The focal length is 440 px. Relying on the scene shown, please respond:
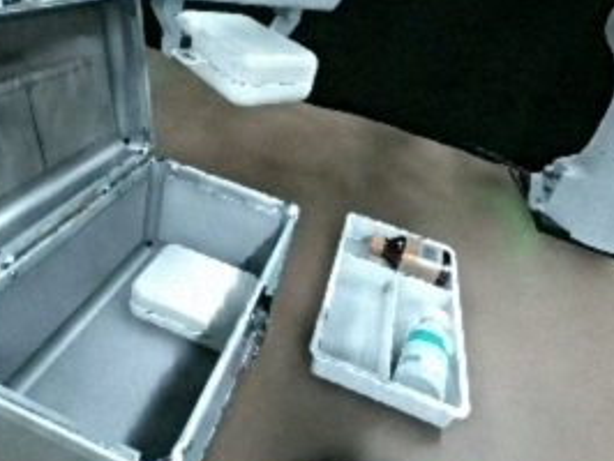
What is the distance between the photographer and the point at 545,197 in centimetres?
81.2

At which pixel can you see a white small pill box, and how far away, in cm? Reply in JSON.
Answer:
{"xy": [250, 74], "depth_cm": 26.8}

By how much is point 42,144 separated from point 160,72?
634 millimetres

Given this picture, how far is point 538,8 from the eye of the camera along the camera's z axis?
0.76 metres

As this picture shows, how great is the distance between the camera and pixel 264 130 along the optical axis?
31.41 inches

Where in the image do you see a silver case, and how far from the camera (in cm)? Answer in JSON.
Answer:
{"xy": [15, 107], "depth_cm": 29.8}

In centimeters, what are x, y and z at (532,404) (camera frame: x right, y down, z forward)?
(22.2, 15.2, 50.0)

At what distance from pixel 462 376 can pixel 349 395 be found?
0.10 m

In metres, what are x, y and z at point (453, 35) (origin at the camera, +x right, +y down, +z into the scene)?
(0.296, -0.413, 0.823)

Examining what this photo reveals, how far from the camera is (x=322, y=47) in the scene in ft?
2.88

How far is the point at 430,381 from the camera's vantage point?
426 millimetres

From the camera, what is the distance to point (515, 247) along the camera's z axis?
71.4cm

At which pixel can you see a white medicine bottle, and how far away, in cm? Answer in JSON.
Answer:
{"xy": [418, 346], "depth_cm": 45.3}

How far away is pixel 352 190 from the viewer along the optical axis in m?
0.72

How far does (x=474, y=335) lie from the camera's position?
0.55m

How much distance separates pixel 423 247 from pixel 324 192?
0.629 ft
